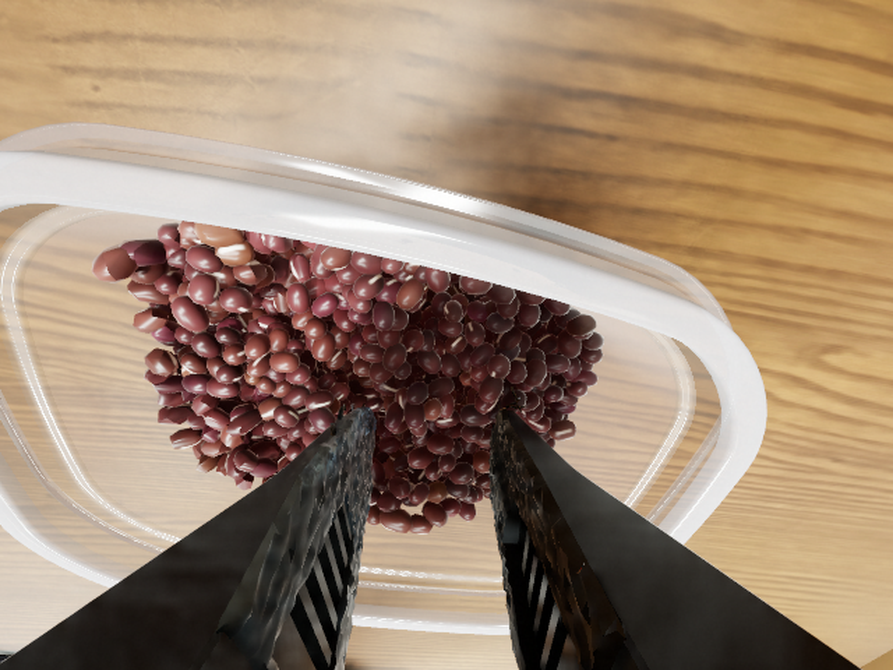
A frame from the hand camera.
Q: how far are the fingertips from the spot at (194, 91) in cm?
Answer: roughly 12.3 cm
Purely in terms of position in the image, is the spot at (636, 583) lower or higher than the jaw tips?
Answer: lower
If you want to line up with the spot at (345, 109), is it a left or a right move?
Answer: left
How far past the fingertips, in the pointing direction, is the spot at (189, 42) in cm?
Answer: roughly 5.0 cm
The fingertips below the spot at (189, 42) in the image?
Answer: yes
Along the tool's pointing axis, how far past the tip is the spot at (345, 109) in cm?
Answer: roughly 5.0 cm
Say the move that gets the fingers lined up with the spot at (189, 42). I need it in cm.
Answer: 7.0 cm to the left, then 9.8 cm up
